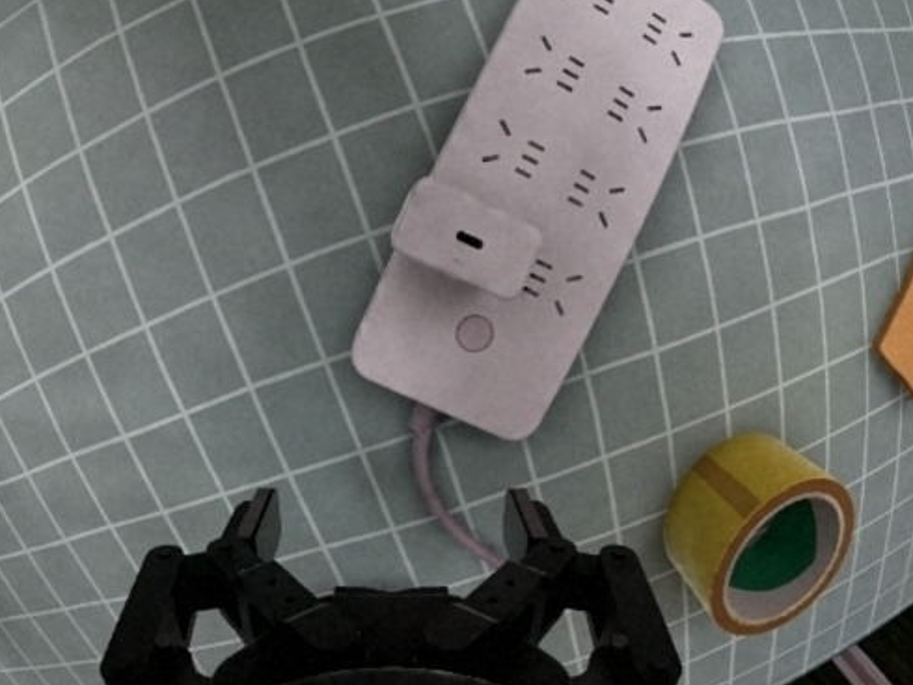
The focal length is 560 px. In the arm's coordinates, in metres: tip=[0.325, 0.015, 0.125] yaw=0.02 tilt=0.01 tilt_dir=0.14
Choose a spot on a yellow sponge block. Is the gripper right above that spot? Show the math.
Yellow sponge block: pixel (897, 343)
Where the gripper would land: (391, 440)
Error right in the picture ≈ 0.312 m
Error up in the picture ≈ 0.059 m
Picture right, in the arm's axes = (cos(yaw), sin(yaw)) = (cos(0.02), sin(0.02)) = (1.000, 0.020)
Picture up, in the arm's axes = (-sin(yaw), cos(yaw)) = (-0.020, 1.000)
Move = error right * picture right + error up * picture up = 0.312 * (1.000, 0.020) + 0.059 * (-0.020, 1.000) = (0.311, 0.065) m
New position = tip + move = (0.325, 0.015) + (0.311, 0.065) = (0.636, 0.080) m
Length of the move = sqrt(0.311^2 + 0.065^2) = 0.318 m
Lined up (within 0.02 m)? 0.318 >= 0.02, so no
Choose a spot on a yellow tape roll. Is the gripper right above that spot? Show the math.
Yellow tape roll: pixel (813, 514)
Where the gripper would land: (391, 440)
Error right in the picture ≈ 0.242 m
Error up in the picture ≈ -0.040 m
Picture right, in the arm's axes = (cos(yaw), sin(yaw)) = (cos(0.02), sin(0.02)) = (1.000, 0.020)
Picture up, in the arm's axes = (-sin(yaw), cos(yaw)) = (-0.020, 1.000)
Move = error right * picture right + error up * picture up = 0.242 * (1.000, 0.020) + (-0.040) * (-0.020, 1.000) = (0.243, -0.035) m
New position = tip + move = (0.325, 0.015) + (0.243, -0.035) = (0.568, -0.020) m
Length of the move = sqrt(0.243^2 + (-0.035)^2) = 0.246 m
Lined up (within 0.02 m)? 0.246 >= 0.02, so no
